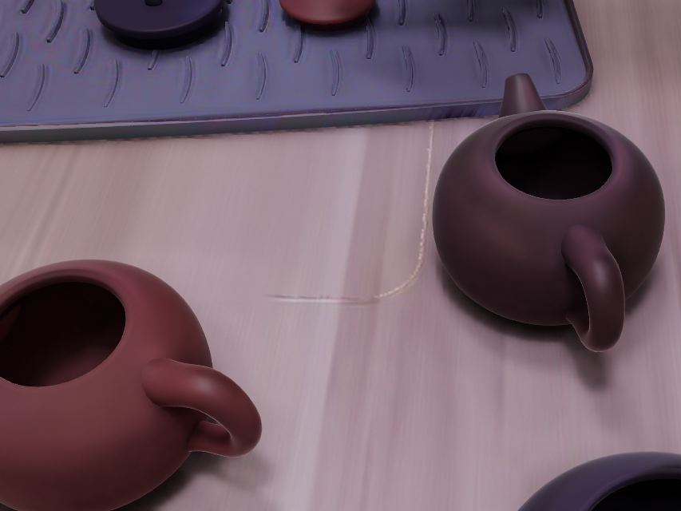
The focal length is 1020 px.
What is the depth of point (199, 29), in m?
0.460
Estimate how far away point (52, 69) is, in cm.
45.2
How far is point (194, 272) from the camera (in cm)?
37.8
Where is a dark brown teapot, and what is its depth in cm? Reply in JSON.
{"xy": [568, 197], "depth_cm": 39.3}
